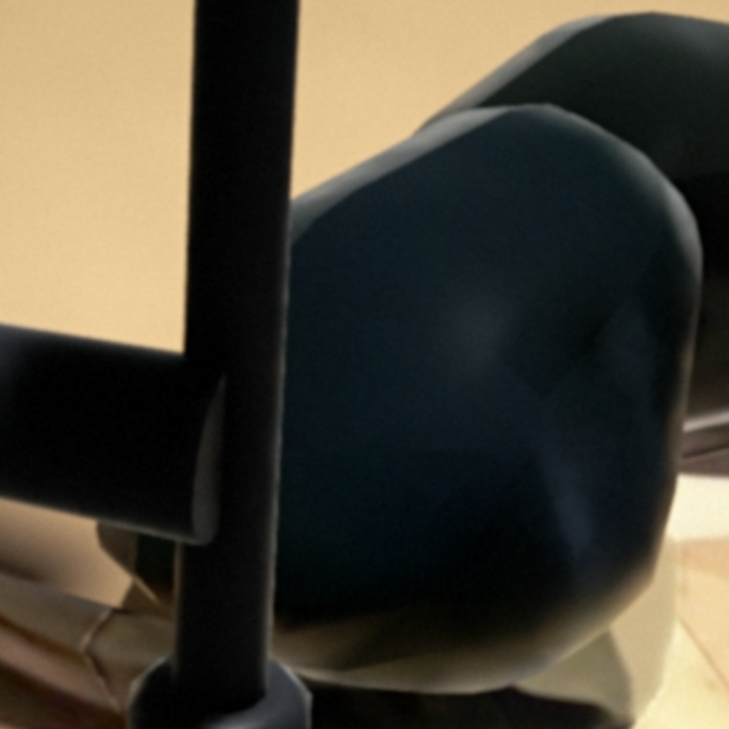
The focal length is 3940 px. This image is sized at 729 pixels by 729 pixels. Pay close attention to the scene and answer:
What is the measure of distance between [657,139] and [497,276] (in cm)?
20.0

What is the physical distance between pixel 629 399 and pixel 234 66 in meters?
0.474

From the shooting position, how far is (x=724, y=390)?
1.450 m

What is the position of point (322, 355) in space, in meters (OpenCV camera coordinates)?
(-0.013, -0.003, 1.235)

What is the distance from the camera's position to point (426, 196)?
1263 millimetres

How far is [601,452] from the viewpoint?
1.241 meters

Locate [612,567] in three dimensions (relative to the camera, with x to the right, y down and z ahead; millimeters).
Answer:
(79, 65, 1257)

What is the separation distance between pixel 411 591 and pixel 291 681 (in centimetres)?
34.0

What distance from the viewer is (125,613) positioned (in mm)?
1355

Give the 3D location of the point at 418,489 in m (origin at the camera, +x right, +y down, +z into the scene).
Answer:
(0.017, 0.039, 1.219)

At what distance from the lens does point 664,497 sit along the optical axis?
1.269 metres

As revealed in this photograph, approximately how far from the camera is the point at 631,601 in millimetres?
1286

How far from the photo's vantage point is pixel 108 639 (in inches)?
52.64

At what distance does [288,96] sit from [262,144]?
0.036ft

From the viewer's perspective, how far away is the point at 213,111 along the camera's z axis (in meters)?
0.795

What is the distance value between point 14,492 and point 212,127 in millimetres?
94

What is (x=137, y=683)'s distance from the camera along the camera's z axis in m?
0.887
